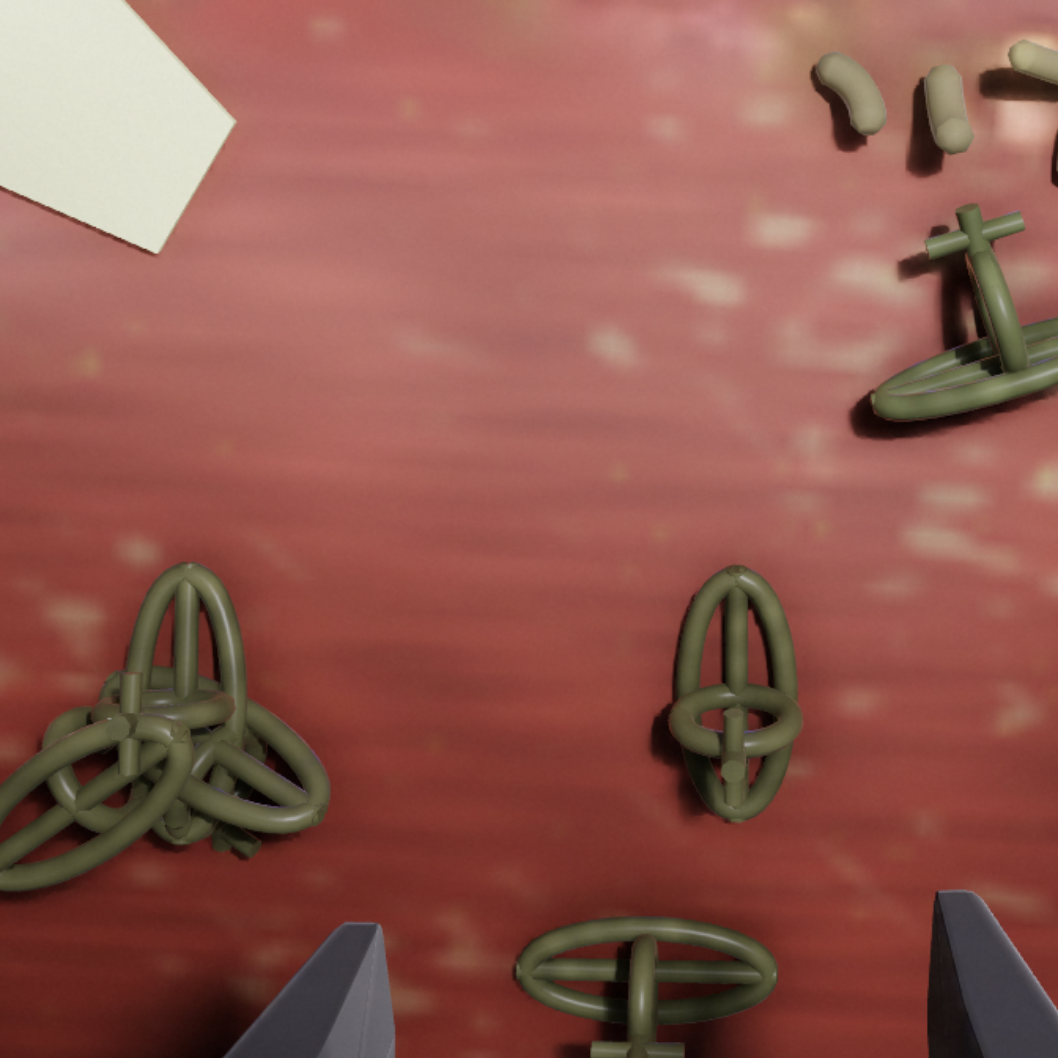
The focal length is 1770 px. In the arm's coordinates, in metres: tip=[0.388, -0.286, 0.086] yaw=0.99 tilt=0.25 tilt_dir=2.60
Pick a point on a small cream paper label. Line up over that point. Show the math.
Small cream paper label: pixel (30, 88)
Where the gripper would land: (692, 630)
Offset right in the image ~ -0.068 m
Offset up in the image ~ 0.060 m
Image right, in the arm's axes = (cos(yaw), sin(yaw)) = (cos(0.99), sin(0.99)) = (0.549, 0.836)
Image up, in the arm's axes = (-sin(yaw), cos(yaw)) = (-0.836, 0.549)
Move = offset right * image right + offset up * image up = -0.068 * (0.549, 0.836) + 0.060 * (-0.836, 0.549) = (-0.087, -0.024) m
Goal = tip + move = (0.388, -0.286) + (-0.087, -0.024) = (0.301, -0.310) m
Distance to move = sqrt((-0.087)**2 + (-0.024)**2) = 0.090 m
Lined up to begin with (within 0.02 m)? 0.090 >= 0.02, so no
